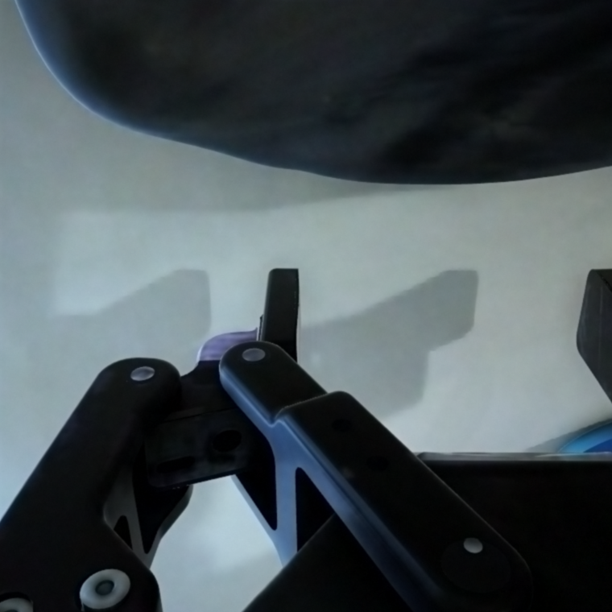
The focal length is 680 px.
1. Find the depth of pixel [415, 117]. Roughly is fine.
Roughly 10 centimeters.
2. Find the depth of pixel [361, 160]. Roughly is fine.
Roughly 11 centimeters.
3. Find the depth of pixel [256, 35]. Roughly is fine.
Roughly 7 centimeters.
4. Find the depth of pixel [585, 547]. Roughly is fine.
Roughly 8 centimeters.
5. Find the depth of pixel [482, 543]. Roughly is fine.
Roughly 7 centimeters.
